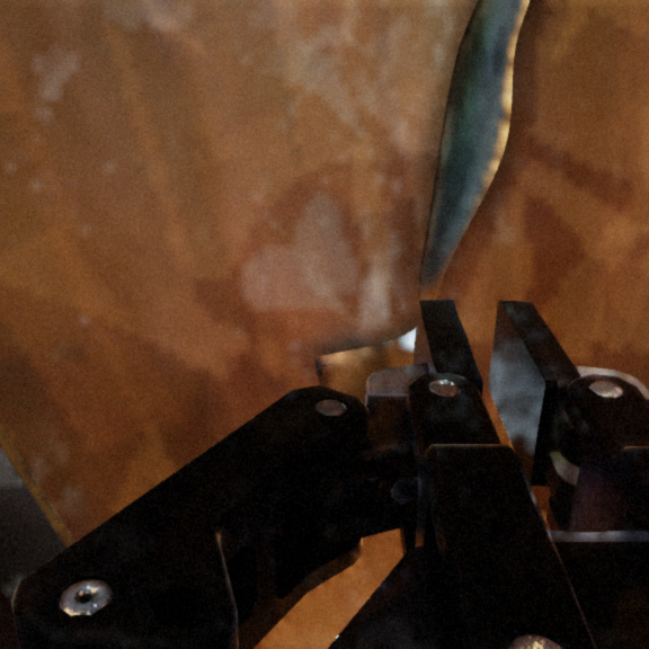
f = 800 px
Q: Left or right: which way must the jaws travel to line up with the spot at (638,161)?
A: Right.
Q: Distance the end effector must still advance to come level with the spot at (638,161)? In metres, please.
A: 0.123 metres.
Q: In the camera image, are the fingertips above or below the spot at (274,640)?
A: Above.
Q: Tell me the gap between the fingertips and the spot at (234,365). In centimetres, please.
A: 18.4 centimetres.
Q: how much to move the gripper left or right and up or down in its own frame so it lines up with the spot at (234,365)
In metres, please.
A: Left 0.068 metres, down 0.083 metres.
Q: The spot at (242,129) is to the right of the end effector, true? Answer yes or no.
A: No.
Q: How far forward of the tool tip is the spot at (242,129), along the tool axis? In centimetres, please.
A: 10.9 centimetres.
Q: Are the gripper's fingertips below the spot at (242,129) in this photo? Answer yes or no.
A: Yes.
